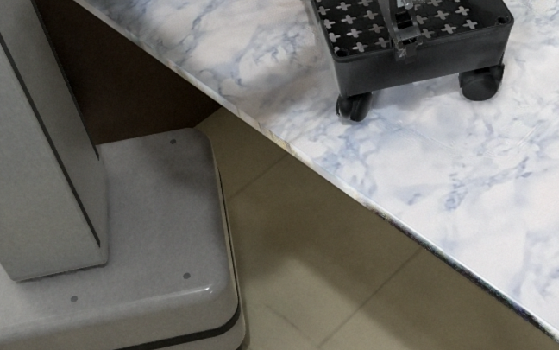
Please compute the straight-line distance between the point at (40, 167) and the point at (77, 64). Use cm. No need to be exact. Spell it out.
Fifty-one centimetres
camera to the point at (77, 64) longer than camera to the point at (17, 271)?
Yes
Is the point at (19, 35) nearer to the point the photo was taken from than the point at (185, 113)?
Yes
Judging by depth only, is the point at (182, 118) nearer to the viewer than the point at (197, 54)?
No
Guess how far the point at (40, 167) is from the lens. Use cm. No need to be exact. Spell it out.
One hundred twelve centimetres
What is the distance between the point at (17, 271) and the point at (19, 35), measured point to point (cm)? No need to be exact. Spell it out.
Forty-two centimetres
